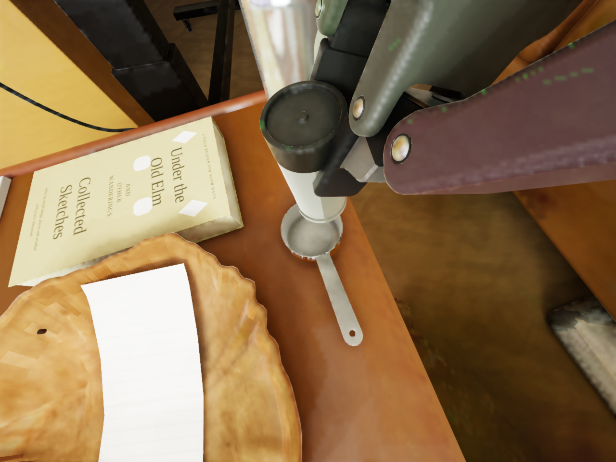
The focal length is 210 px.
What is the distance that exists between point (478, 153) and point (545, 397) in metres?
0.818

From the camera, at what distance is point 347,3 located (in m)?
0.062

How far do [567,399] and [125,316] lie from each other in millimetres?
879

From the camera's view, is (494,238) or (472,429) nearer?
(472,429)

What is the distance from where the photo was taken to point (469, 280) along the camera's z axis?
0.600 m

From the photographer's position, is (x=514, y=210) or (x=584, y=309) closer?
(x=584, y=309)

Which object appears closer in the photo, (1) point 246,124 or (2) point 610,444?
(1) point 246,124

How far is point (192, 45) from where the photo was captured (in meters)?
1.155

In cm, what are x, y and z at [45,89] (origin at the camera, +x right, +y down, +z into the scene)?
(-75.2, -40.6, 60.1)

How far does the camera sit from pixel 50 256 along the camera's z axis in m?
0.194

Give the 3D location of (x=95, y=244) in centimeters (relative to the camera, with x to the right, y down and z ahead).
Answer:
(-19.6, 1.3, 19.4)

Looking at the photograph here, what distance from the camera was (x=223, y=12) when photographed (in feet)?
2.718

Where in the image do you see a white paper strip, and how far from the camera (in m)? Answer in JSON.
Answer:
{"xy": [160, 405], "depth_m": 0.161}

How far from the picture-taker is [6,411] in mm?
155

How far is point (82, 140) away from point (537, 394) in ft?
5.080

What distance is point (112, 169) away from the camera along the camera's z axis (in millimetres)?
226

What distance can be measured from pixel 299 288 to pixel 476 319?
61.8 centimetres

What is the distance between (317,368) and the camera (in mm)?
171
